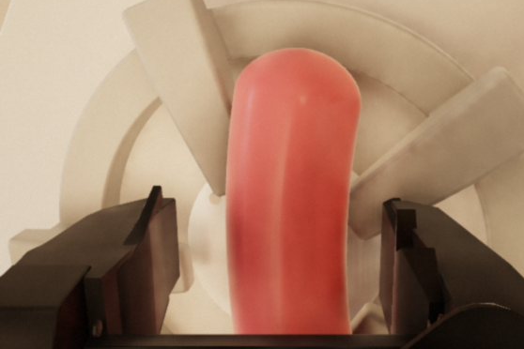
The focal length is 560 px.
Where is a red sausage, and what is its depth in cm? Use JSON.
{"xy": [285, 267], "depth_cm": 10.8}
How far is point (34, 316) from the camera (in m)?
0.072
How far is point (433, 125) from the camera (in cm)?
11.6
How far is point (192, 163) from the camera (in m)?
0.152
